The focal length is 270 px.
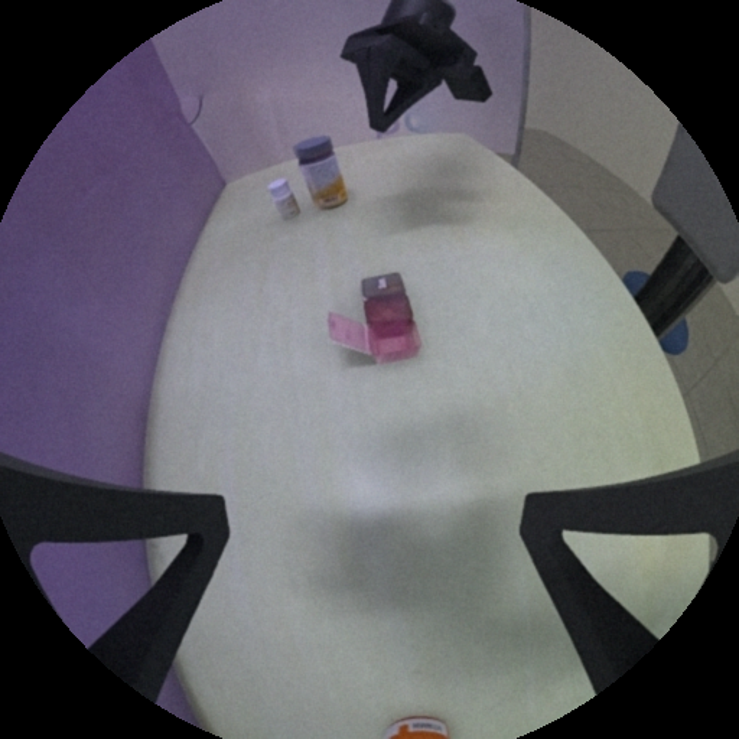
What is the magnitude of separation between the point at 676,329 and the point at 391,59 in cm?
98.8

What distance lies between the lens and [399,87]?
0.151 metres

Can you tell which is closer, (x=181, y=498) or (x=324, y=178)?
(x=181, y=498)

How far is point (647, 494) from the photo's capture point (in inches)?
1.02

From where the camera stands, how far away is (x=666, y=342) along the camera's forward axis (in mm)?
442

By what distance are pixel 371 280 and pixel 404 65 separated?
0.205 metres

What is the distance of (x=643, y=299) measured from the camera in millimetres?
340

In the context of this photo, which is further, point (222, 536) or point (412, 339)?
point (412, 339)

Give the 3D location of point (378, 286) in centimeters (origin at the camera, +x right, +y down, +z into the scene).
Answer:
(0.9, -7.6, 24.4)

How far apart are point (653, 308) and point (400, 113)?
0.560 m

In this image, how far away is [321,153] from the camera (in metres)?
0.270

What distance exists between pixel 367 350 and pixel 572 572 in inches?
7.47

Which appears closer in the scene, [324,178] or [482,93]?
[482,93]

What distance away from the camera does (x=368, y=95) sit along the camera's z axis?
5.52 inches

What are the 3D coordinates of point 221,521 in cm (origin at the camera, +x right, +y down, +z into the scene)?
(-4.3, 4.4, 6.2)

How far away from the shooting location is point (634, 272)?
1.813 ft

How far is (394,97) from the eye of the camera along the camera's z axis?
154 millimetres
